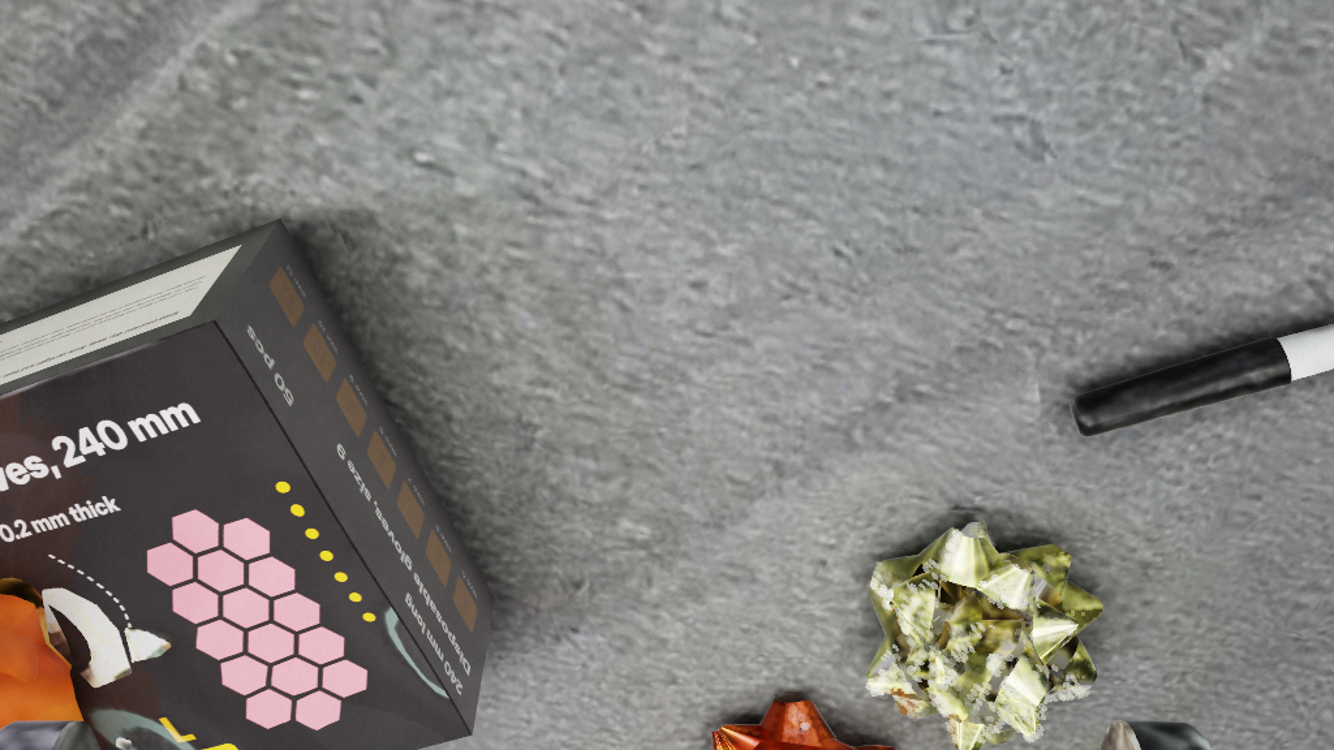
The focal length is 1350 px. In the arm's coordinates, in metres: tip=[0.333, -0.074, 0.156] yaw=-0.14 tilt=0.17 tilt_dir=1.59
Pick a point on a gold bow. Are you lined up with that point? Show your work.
Gold bow: at (999, 643)
Going straight down, the gripper lands at: (666, 55)
Offset right in the picture ≈ 0.092 m
Offset up in the picture ≈ -0.157 m
Picture right, in the arm's axes = (cos(yaw), sin(yaw)) = (cos(-0.14), sin(-0.14)) = (0.990, -0.140)
Picture up, in the arm's axes = (-sin(yaw), cos(yaw)) = (0.140, 0.990)
Move = offset right · picture right + offset up · picture up = 0.092 · (0.990, -0.140) + (-0.157) · (0.140, 0.990) = (0.069, -0.168) m
Target = tip + move = (0.333, -0.074) + (0.069, -0.168) = (0.402, -0.242) m
Length of the move = √(0.069² + (-0.168)²) = 0.182 m
Lined up (within 0.02 m)? 0.182 ≥ 0.02, so no
